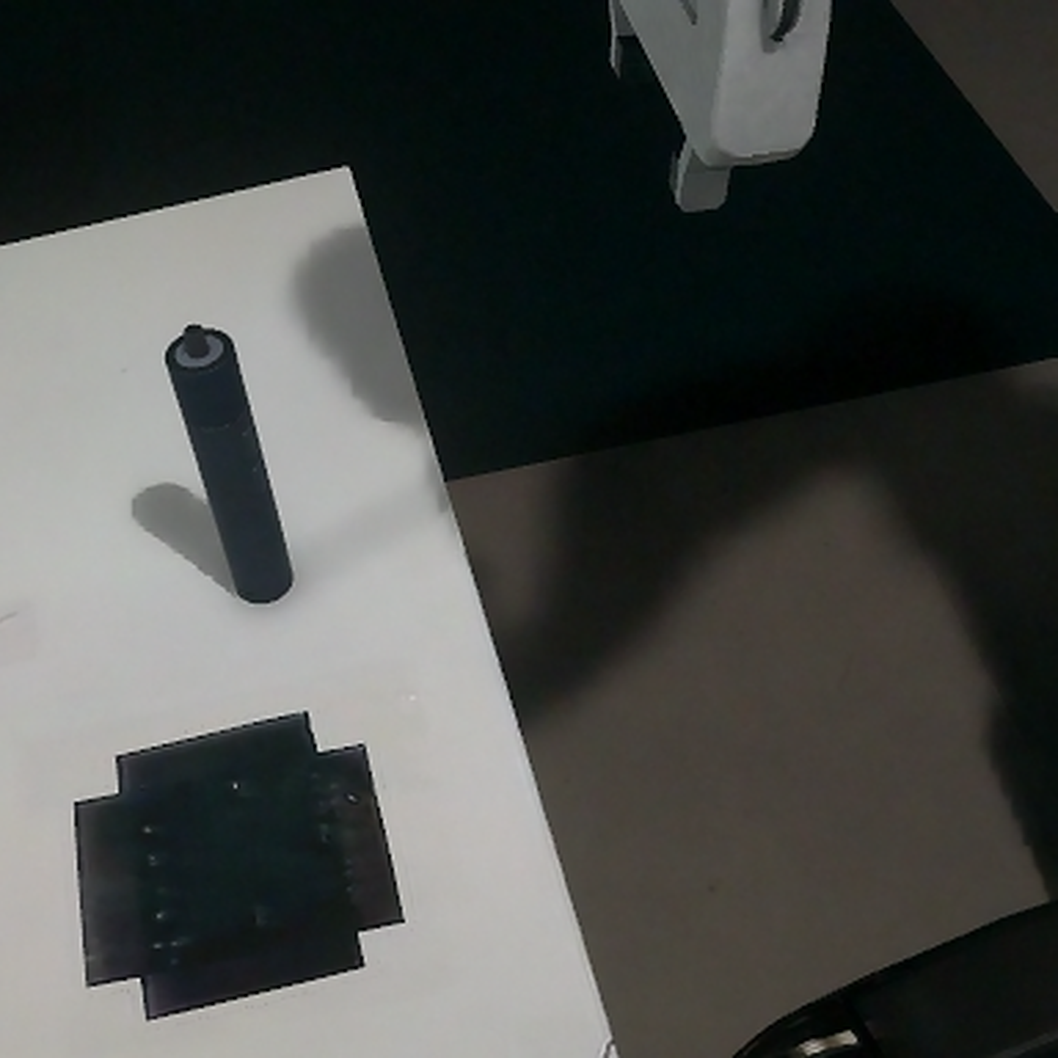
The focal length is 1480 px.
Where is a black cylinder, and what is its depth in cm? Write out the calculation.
Position in the image: (216, 387)
Edges: (198, 472), (263, 455)
Apparent span = √((263 − 198)² + (472 − 455)²) = 67 px
True span ≈ 3.4 cm
Depth = focal length × true span ÷ apparent span = 1480 × 3.4 ÷ 67 = 75.1 cm
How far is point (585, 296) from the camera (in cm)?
210.2
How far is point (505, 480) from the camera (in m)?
1.90
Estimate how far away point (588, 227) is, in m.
2.20
